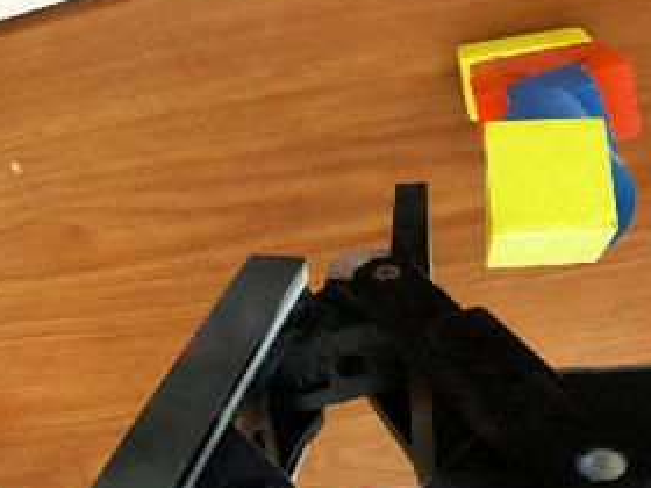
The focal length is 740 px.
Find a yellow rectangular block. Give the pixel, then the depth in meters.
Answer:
(521, 47), 0.311 meters

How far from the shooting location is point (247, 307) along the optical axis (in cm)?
11.1

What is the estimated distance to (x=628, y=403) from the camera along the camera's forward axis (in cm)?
9.1

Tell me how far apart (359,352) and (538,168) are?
7.0cm

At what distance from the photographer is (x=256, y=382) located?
10.4 centimetres

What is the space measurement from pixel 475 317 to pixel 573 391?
0.02m

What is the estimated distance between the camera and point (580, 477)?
7.3cm

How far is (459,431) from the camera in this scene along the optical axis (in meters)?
0.11

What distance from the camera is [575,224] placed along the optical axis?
0.525 ft

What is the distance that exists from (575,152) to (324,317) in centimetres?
7.8

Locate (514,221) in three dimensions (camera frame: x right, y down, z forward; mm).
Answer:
(42, -5, 163)

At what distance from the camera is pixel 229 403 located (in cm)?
9.4

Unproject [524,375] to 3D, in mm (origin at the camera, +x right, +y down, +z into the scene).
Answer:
(25, 17, 90)

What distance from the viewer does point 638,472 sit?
0.237ft
